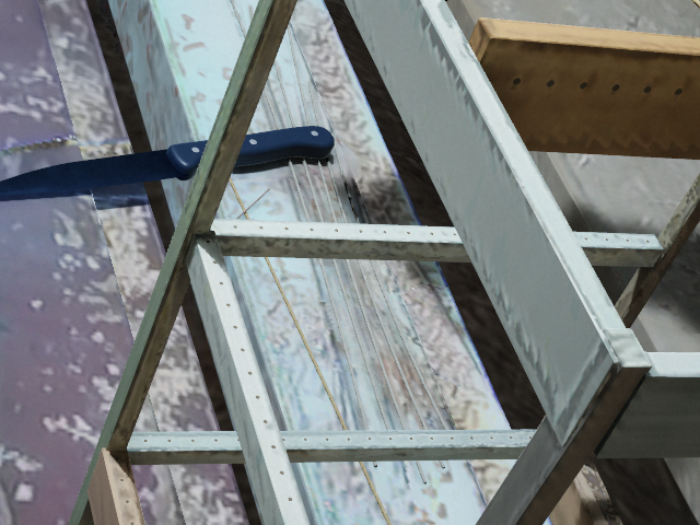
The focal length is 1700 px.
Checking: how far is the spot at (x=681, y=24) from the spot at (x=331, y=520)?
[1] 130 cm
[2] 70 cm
[2] 70 cm
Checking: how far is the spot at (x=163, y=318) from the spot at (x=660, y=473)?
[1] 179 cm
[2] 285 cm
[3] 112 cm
[3] 112 cm
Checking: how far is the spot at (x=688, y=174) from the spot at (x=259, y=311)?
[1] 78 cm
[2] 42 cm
[2] 42 cm
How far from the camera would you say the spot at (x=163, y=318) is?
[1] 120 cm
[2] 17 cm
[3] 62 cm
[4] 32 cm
[3] 62 cm
